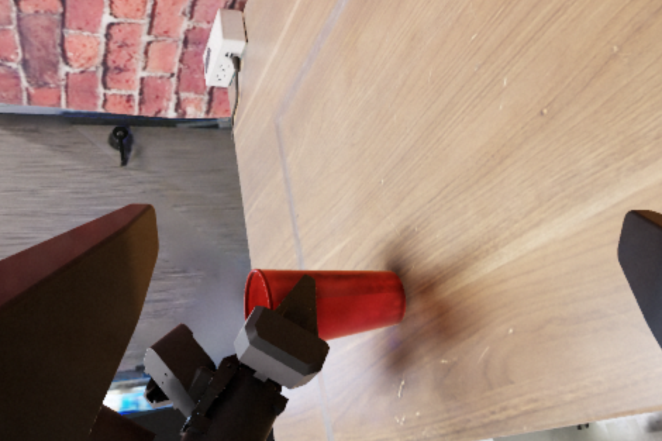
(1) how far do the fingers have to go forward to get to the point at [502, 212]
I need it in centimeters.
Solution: ~28.7cm
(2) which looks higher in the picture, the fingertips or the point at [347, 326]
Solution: the fingertips
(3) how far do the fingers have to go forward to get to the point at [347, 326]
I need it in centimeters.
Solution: ~32.9cm
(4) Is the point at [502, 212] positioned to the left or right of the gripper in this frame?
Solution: right
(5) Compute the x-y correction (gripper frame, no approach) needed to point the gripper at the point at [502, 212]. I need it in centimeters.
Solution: right 11.3cm / down 14.3cm
